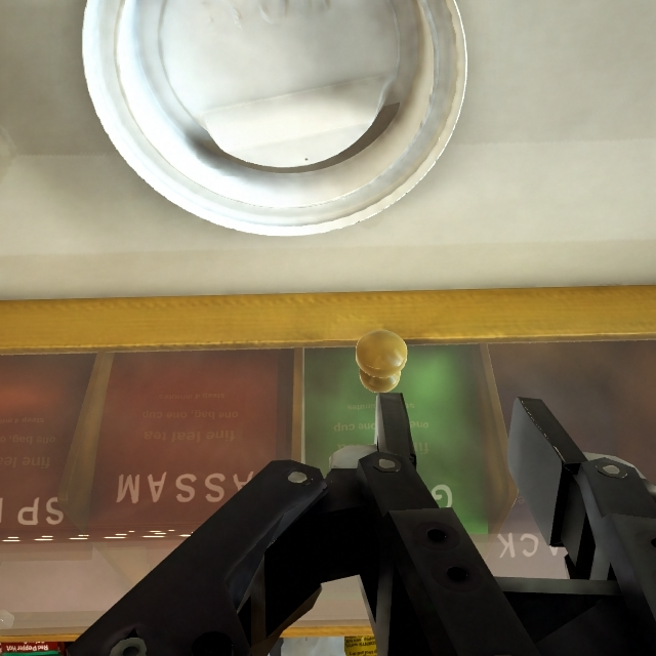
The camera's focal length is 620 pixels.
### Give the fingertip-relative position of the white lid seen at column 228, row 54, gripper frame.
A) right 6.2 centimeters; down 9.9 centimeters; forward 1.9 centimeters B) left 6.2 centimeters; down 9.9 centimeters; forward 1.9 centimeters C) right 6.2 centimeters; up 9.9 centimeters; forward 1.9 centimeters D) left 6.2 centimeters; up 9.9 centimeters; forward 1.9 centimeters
D

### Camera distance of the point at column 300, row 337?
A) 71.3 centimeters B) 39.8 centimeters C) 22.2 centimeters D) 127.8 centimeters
C

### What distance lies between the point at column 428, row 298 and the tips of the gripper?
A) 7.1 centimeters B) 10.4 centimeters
A

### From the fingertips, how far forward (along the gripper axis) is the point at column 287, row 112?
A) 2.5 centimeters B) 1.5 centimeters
A

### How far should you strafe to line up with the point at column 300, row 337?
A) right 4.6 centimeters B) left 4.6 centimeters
B

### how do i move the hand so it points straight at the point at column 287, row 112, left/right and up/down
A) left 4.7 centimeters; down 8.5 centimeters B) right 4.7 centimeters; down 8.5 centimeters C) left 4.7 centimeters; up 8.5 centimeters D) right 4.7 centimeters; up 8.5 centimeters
C

